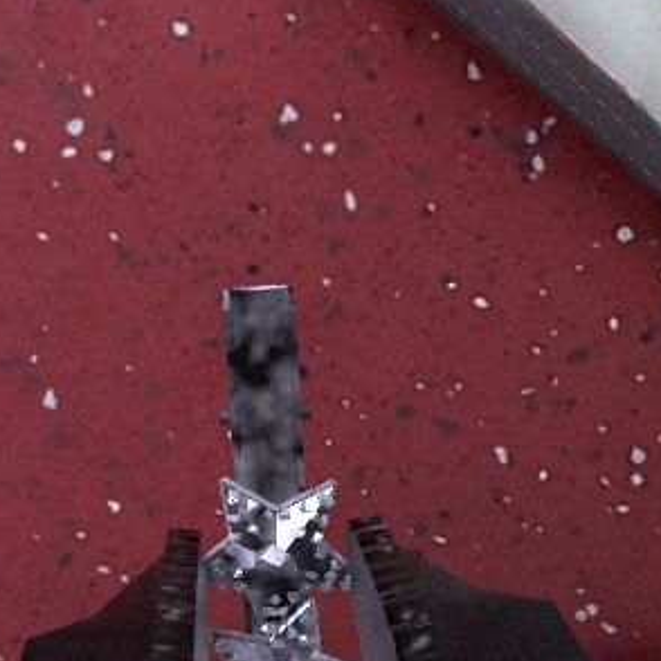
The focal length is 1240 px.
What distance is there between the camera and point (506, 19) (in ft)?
0.73

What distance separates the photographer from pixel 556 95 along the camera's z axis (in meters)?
0.24

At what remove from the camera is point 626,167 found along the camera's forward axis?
256 mm

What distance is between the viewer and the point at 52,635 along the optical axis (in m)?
0.10

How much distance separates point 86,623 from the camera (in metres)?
0.10

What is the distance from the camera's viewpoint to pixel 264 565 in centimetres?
12.6

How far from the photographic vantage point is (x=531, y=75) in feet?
0.80

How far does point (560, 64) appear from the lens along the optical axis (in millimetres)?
226

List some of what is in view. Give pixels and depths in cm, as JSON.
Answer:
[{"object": "silver star hair clip", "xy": [288, 657], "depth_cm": 13.0}]
